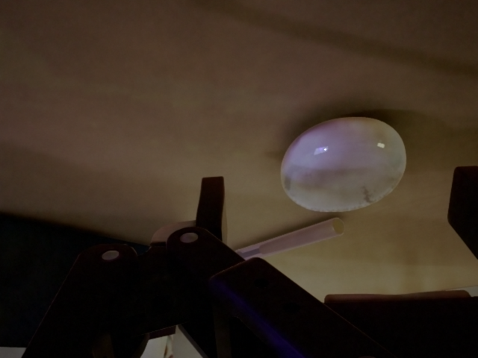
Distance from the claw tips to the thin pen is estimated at 9.7cm.
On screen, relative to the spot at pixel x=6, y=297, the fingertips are higher.
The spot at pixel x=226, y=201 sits 7.2cm from the gripper's fingertips.
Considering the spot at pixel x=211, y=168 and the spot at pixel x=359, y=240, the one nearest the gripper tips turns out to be the spot at pixel x=211, y=168.
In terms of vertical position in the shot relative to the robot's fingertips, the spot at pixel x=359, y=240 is further down.
